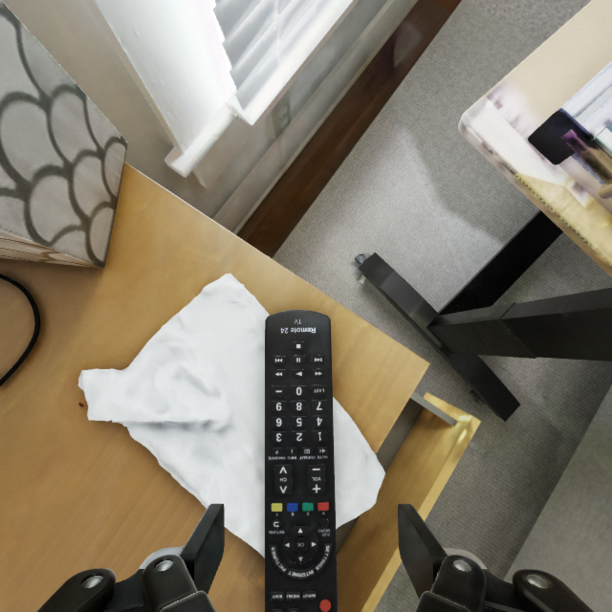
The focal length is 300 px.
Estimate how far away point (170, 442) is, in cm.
21.8
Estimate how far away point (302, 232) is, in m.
1.031
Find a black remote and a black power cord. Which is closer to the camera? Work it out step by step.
Black remote: pixel (309, 473), depth ≈ 21.2 cm
Black power cord: pixel (17, 365), depth ≈ 23.6 cm
Compare the depths: 21.2 < 23.6
Closer to the camera: black remote
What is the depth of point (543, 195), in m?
0.301
